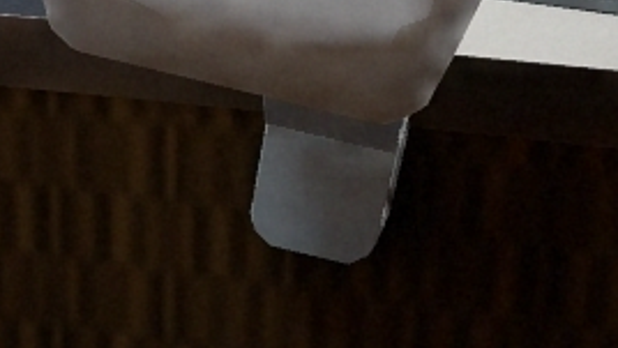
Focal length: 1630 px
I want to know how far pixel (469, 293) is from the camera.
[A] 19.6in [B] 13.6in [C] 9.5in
[C] 9.5in
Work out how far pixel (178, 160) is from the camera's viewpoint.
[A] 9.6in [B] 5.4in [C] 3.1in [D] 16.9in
[A] 9.6in
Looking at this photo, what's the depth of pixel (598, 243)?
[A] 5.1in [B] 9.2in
[B] 9.2in
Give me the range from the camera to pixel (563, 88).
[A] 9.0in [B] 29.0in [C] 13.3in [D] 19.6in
[A] 9.0in
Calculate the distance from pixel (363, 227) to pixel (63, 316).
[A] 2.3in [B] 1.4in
[A] 2.3in
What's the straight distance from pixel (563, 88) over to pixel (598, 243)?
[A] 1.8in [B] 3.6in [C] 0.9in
[C] 0.9in
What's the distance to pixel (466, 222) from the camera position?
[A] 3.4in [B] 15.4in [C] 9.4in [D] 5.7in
[C] 9.4in
